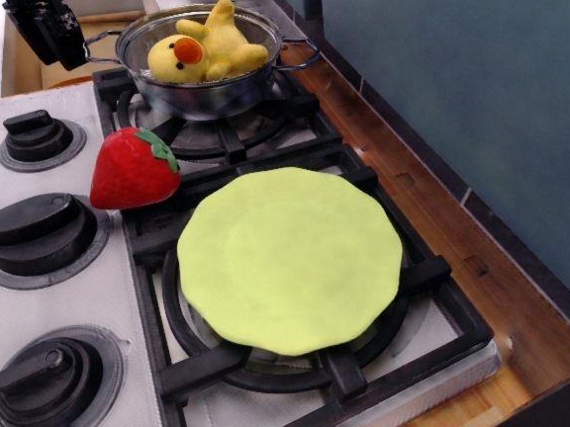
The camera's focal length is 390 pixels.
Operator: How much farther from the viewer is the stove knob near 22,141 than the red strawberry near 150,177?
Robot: Close to 53 mm.
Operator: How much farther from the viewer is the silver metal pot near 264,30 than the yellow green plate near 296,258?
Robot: Close to 92 mm.
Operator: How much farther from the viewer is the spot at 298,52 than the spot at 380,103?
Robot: Close to 69 mm.
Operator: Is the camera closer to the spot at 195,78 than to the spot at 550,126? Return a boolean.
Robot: false
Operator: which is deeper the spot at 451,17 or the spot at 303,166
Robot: That would be the spot at 303,166.
